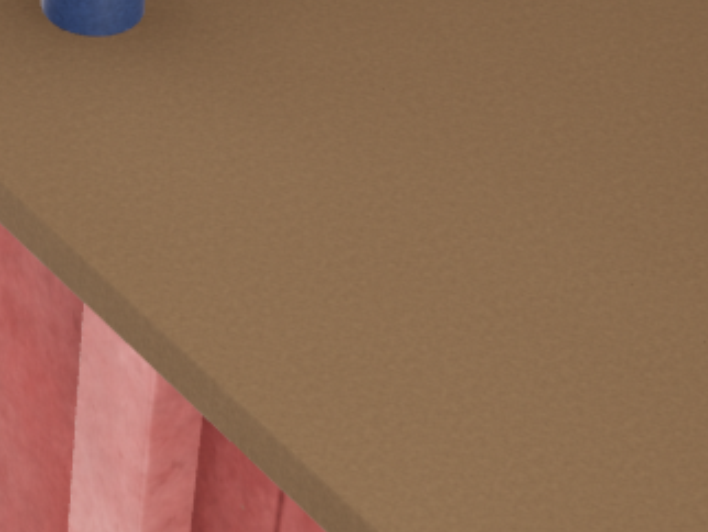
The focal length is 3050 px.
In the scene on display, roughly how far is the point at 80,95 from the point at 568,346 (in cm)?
35.5

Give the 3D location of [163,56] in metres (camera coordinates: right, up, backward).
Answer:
(-0.118, 0.131, -1.901)

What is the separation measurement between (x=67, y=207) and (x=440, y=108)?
26.0 cm

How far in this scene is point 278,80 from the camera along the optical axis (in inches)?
74.53

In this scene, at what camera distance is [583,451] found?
5.365 ft

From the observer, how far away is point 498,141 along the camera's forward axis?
1864 mm

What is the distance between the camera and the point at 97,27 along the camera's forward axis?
6.246 ft

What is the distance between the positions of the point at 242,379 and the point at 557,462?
6.92 inches

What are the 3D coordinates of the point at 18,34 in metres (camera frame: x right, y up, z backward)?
(-0.210, 0.145, -1.904)

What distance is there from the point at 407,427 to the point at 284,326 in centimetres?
10.4

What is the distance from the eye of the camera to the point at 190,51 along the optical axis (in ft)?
6.261

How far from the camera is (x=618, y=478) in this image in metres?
1.621

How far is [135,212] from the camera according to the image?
1765 mm

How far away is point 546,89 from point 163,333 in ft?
1.177

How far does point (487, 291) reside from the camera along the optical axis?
5.712 ft

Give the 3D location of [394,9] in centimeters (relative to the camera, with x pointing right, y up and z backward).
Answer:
(2.6, 16.5, -197.3)

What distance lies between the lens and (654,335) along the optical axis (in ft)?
5.660
